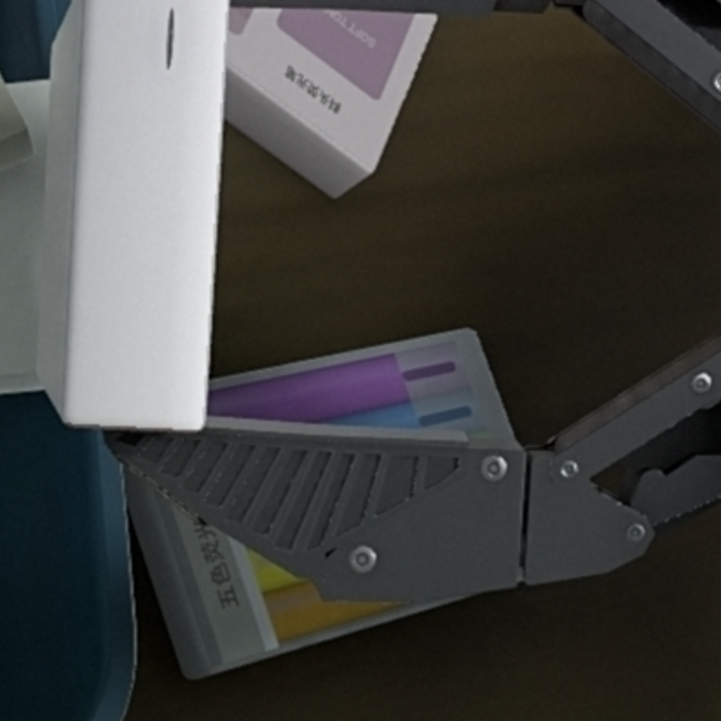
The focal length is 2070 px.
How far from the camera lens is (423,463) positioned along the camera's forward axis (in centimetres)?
36.4

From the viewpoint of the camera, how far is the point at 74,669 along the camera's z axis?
49.1 centimetres

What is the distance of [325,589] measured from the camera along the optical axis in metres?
0.365

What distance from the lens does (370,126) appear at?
0.650 metres

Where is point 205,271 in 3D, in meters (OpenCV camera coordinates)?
(-0.026, -0.015, 0.341)

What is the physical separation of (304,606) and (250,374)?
0.069m

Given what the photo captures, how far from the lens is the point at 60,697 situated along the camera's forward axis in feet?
1.608

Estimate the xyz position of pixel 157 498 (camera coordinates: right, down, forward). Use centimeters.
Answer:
(-5.6, 3.8, 56.6)

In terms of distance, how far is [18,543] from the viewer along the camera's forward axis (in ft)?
1.702

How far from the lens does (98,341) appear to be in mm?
338

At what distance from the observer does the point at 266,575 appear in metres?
0.578

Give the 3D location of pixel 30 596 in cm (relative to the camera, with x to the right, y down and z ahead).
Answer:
(-8.2, 5.9, 51.1)

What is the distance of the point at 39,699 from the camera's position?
49.8 cm
